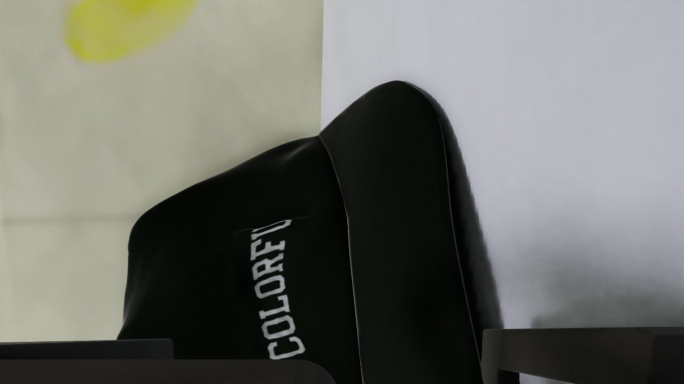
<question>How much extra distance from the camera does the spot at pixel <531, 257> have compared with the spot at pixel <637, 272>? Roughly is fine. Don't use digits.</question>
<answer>three centimetres</answer>
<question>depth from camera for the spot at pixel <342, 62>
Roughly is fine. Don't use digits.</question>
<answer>twenty-nine centimetres</answer>
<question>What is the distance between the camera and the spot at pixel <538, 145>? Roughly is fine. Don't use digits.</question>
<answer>fifteen centimetres</answer>
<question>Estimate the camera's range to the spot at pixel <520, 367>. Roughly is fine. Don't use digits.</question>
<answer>twelve centimetres</answer>
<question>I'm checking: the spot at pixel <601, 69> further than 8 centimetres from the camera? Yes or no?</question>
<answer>yes</answer>
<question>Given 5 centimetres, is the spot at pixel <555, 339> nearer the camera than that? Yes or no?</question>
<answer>no</answer>
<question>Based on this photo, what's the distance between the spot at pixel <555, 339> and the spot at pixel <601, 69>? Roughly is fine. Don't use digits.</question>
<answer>seven centimetres</answer>
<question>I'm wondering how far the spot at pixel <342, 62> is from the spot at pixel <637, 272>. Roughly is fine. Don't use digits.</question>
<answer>twenty-one centimetres</answer>
